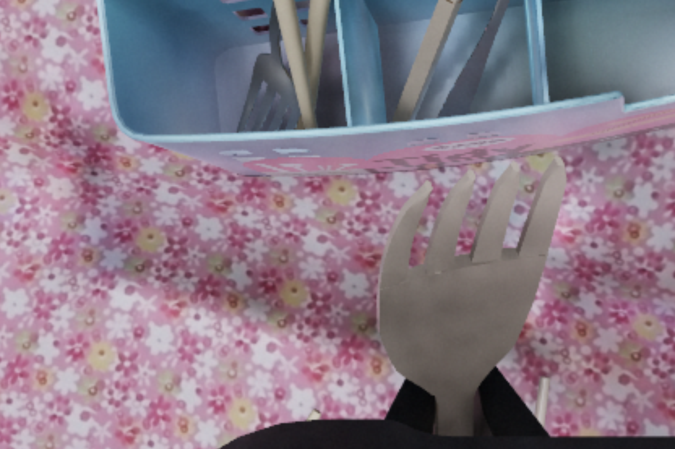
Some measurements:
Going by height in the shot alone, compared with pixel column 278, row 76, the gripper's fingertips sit lower.
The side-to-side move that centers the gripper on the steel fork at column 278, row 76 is 5.5cm to the left.
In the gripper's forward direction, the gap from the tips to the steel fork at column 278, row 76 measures 17.3cm.
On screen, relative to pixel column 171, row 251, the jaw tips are lower.
